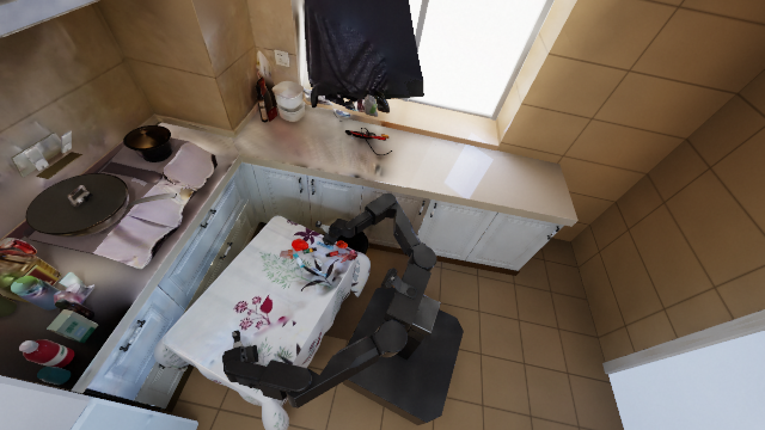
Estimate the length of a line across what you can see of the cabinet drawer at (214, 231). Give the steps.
True span ≈ 80.6 cm
Opposite edges: (170, 298), (245, 186)
Apparent span = sqrt((245 - 170)^2 + (298 - 186)^2) = 135 px
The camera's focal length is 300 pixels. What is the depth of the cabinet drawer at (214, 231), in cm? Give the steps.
Distance = focal length * true span / apparent span = 300 * 80.6 / 135 = 179.1 cm
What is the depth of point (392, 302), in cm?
122.7
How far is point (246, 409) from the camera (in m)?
1.655
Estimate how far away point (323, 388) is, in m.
1.022
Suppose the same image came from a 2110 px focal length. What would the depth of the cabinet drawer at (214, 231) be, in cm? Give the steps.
Distance = focal length * true span / apparent span = 2110 * 80.6 / 135 = 1259.7 cm
